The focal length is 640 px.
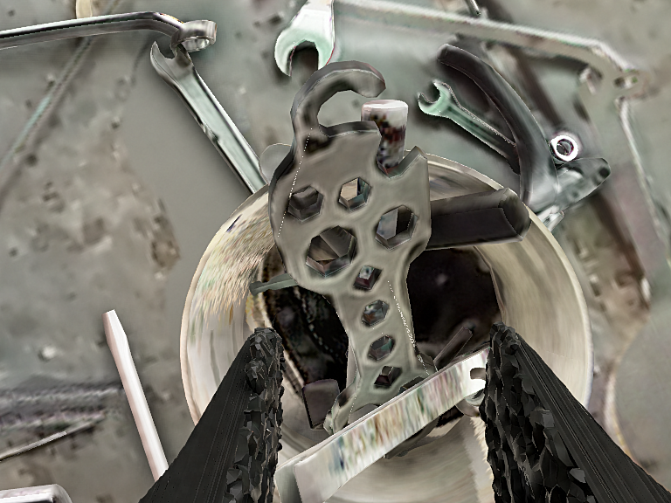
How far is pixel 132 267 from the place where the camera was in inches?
13.37

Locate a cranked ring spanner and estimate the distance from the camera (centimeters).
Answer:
(195, 38), 32.9 centimeters

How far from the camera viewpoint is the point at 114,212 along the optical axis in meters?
0.341

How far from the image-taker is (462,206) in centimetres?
19.5

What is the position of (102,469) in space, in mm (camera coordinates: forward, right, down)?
(334, -122, 114)

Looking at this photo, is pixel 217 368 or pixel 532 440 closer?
pixel 532 440

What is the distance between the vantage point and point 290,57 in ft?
1.119

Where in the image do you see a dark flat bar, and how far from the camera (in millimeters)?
[474,215], 191 millimeters

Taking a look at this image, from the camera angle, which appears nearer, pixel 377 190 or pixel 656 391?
pixel 377 190

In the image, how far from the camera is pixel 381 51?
0.346m

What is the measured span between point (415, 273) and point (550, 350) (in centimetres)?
6.8

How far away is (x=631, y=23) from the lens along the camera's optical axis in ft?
1.136

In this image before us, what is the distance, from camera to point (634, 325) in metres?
0.337

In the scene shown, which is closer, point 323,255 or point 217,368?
point 217,368

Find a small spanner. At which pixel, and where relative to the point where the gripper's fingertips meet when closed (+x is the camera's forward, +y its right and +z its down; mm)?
(464, 116), offset (225, 60, -90)

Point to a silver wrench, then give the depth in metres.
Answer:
(358, 452), 0.196 metres

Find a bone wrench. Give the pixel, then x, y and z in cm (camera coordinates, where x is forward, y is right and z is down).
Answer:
(321,146), at (16.4, -0.3, -2.7)

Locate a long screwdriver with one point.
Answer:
(152, 440)

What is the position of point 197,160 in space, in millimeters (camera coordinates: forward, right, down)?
(343, -74, -49)

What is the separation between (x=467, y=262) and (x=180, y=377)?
6.53 inches

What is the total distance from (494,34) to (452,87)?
0.122 feet

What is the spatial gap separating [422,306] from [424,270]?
0.016 meters

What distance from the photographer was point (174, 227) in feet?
1.118
